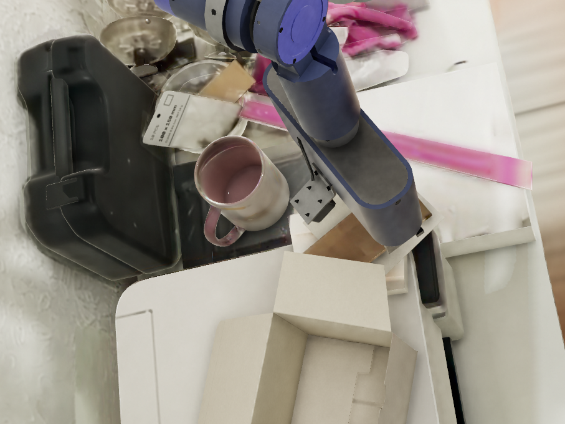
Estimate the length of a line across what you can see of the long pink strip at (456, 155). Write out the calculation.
Actual size ≈ 2.9 cm
Edges: (453, 171), (459, 146)
Size in the image = √((459 - 453)² + (171 - 146)²) = 26 px
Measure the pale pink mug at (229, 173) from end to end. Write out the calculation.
Actual size ≈ 11.6 cm
Edges: (214, 141), (256, 230)
Size in the image = √((256 - 214)² + (230 - 141)²) = 98 px
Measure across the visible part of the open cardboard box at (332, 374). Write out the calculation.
Actual size ≈ 19.8 cm
Edges: (211, 355), (411, 387)
Size in the image = √((411 - 211)² + (387 - 355)²) = 203 px
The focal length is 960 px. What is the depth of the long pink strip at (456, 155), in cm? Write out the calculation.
Depth = focal length × actual size / size in the image = 960 × 2.9 / 26 = 107.1 cm
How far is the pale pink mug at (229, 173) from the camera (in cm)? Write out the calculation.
Depth = focal length × actual size / size in the image = 960 × 11.6 / 98 = 113.6 cm
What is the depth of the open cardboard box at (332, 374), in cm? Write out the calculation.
Depth = focal length × actual size / size in the image = 960 × 19.8 / 203 = 93.6 cm
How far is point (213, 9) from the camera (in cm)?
59.4
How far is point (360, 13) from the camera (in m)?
1.176
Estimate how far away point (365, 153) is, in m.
0.718
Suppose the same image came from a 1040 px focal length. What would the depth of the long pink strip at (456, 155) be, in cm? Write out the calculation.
Depth = focal length × actual size / size in the image = 1040 × 2.9 / 26 = 116.0 cm
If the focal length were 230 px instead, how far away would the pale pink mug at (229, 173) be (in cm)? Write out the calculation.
Depth = focal length × actual size / size in the image = 230 × 11.6 / 98 = 27.2 cm
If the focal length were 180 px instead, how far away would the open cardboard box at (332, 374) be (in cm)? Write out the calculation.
Depth = focal length × actual size / size in the image = 180 × 19.8 / 203 = 17.6 cm
